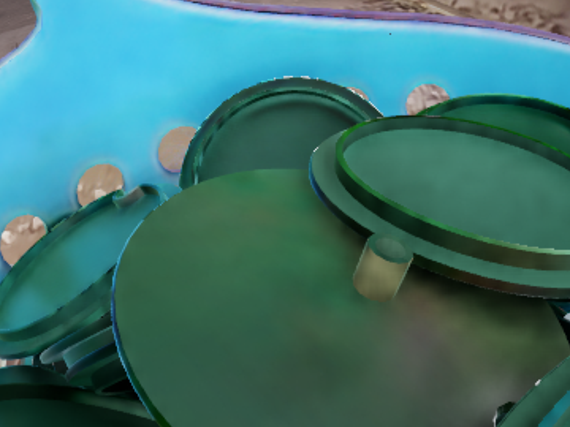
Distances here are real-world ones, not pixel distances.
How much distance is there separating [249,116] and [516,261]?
112mm

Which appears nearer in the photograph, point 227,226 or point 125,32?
point 227,226

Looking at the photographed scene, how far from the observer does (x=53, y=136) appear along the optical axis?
16.2 centimetres

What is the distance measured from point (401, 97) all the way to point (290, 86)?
0.213ft

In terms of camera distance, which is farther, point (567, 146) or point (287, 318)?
point (567, 146)

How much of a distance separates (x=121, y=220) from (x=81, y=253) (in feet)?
0.05

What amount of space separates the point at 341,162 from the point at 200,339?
50 millimetres

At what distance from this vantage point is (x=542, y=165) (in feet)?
0.38

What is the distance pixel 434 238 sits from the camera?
78mm

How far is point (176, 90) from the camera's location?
7.26 inches

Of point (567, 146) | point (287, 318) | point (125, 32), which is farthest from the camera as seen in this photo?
point (125, 32)

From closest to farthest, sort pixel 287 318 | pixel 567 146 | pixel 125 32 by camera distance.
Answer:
pixel 287 318, pixel 567 146, pixel 125 32

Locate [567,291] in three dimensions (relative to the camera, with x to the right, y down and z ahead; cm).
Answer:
(4.5, 1.1, 6.9)

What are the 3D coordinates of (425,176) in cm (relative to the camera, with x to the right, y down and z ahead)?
(3.0, -0.8, 10.5)

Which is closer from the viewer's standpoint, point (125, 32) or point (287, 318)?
point (287, 318)

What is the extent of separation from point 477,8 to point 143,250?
42.01 inches

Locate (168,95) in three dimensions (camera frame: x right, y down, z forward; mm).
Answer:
(-44, -46, 184)

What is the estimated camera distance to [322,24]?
0.626 ft

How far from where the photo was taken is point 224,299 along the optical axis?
2.59 inches

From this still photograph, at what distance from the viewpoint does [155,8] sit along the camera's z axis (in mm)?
167

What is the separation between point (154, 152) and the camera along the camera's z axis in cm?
18.9

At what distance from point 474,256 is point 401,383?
2.7 cm

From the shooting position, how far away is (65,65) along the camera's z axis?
157mm
